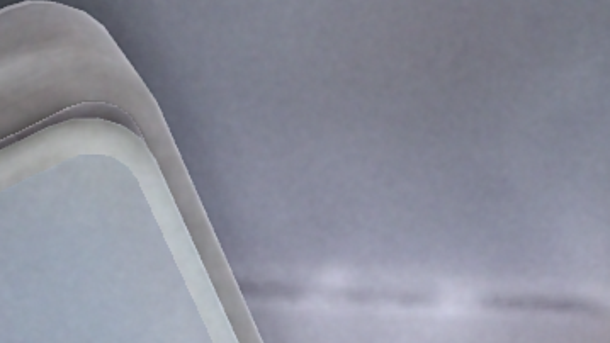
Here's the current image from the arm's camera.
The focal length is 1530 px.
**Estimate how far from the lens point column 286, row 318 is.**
Around 9.2 inches.

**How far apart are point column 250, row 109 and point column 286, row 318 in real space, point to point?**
Around 1.4 inches.

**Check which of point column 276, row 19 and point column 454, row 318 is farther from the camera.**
Point column 454, row 318.

